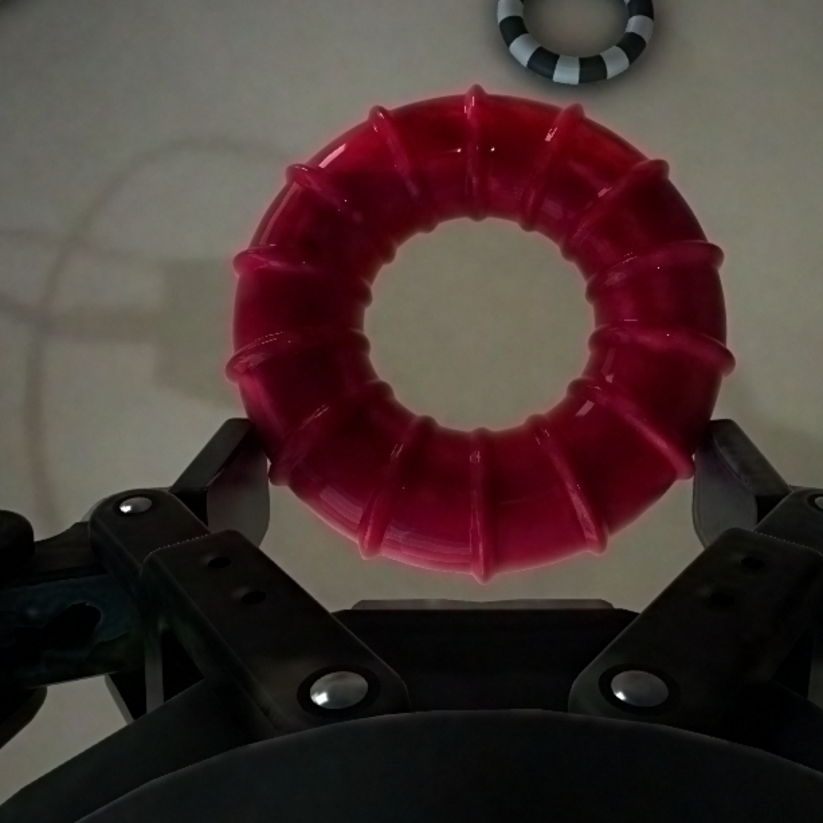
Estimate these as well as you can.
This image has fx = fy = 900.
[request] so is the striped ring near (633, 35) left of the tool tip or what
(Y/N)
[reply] N
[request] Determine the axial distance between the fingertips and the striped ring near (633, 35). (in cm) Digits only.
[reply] 18.9
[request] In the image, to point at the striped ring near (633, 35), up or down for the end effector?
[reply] up
